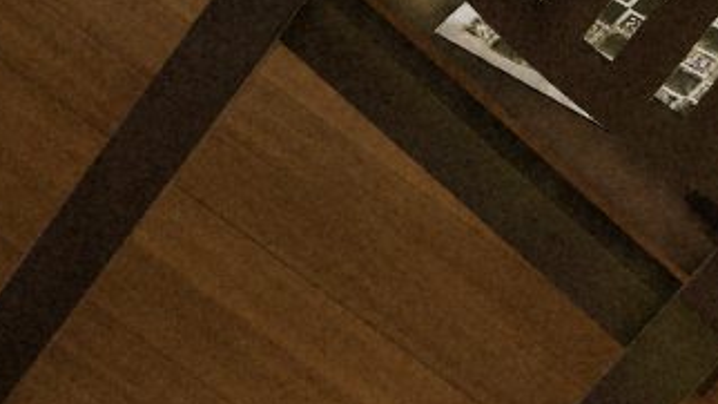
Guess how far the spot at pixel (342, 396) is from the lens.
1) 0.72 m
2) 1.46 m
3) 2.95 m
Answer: 3
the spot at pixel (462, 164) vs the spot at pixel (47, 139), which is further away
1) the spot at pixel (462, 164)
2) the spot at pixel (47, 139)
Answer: 2
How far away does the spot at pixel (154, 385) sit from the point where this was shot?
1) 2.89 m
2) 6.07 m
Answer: 1
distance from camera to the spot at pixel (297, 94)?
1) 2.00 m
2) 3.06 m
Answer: 2
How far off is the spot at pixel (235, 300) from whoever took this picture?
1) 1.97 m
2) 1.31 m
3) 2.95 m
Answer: 3
